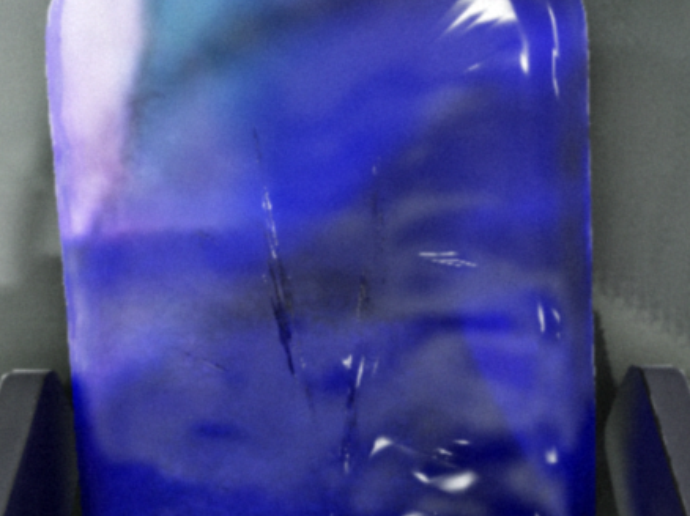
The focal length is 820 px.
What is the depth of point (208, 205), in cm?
10.2
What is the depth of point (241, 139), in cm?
10.2
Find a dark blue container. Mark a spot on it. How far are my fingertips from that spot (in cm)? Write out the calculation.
Where the fingertips would meet: pixel (344, 344), depth: about 13.1 cm
Dark blue container: pixel (402, 30), depth: about 10.0 cm
Forward = object depth - fingertip depth = 10.0 - 13.1 = -3.1 cm
Right of the fingertips: about 0.7 cm
Down from the fingertips: about -4.3 cm
Distance = sqrt(forward^2 + right^2 + down^2) = sqrt((-3.1)^2 + 0.7^2 + (-4.3)^2) = 5.3 cm
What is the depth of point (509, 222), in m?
0.103
